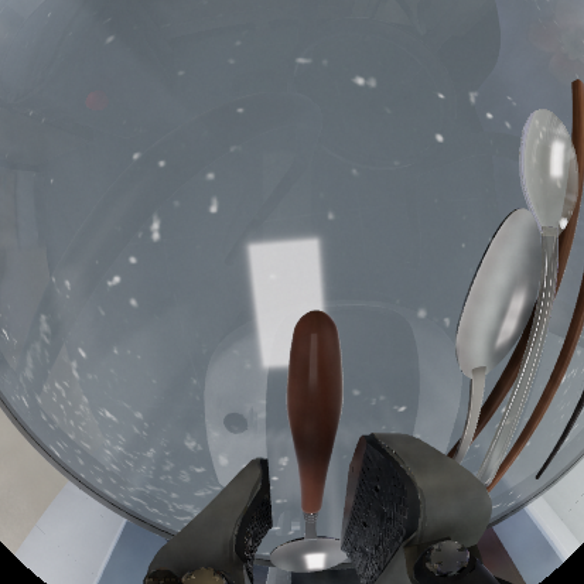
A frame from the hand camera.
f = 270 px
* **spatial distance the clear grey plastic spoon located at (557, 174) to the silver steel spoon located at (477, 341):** 73 mm
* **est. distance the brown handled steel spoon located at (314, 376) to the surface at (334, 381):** 6 mm
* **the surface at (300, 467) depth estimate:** 82 mm
